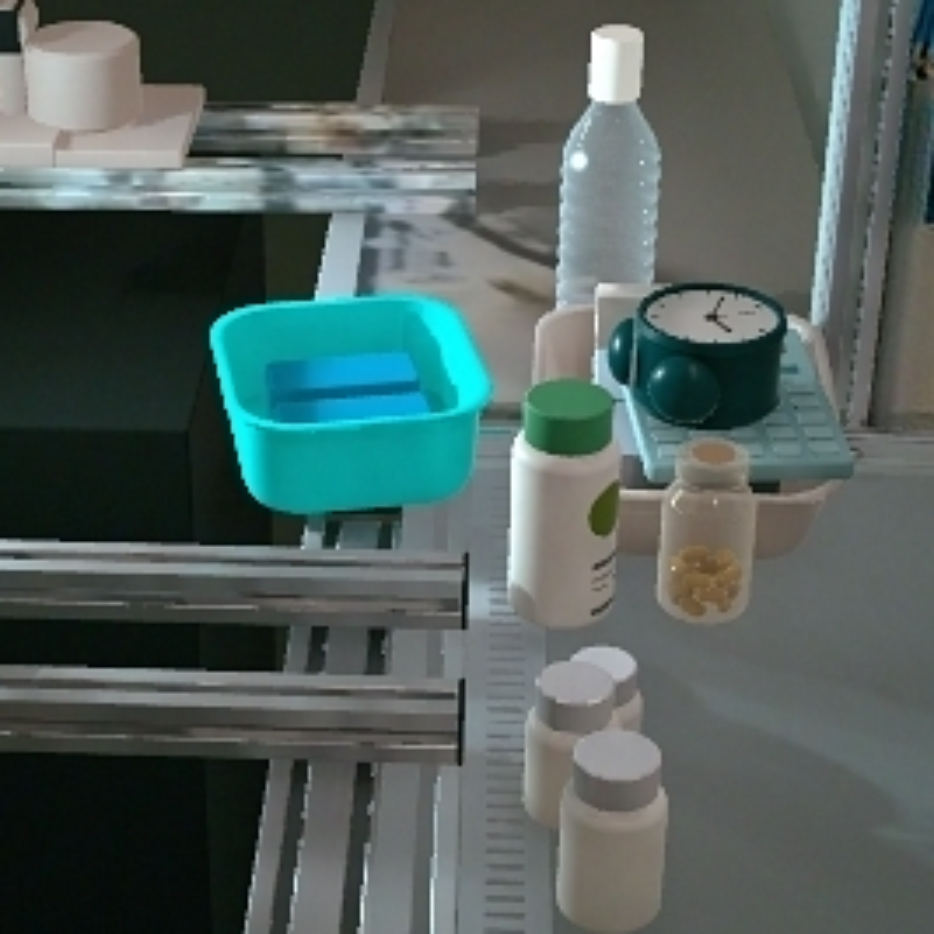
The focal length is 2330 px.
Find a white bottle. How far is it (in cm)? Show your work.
Pixel: (585, 477)
Edges: (561, 629), (569, 378)
Size in the image = sqrt((569 - 561)^2 + (629 - 378)^2) = 251 px
True size ≈ 12.8 cm
Depth = focal length * true size / size in the image = 2330 * 12.8 / 251 = 118.8 cm
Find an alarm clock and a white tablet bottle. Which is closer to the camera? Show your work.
Alarm clock: pixel (715, 341), depth ≈ 121.8 cm
White tablet bottle: pixel (627, 862), depth ≈ 96.0 cm
Depths: 96.0 < 121.8
Answer: white tablet bottle
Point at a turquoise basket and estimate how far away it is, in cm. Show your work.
Pixel: (278, 330)
Edges: (231, 413), (493, 391)
Size in the image = sqrt((493 - 231)^2 + (413 - 391)^2) = 263 px
True size ≈ 14.4 cm
Depth = focal length * true size / size in the image = 2330 * 14.4 / 263 = 127.6 cm
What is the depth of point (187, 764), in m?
1.796
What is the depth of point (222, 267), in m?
1.896
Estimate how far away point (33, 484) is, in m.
1.682
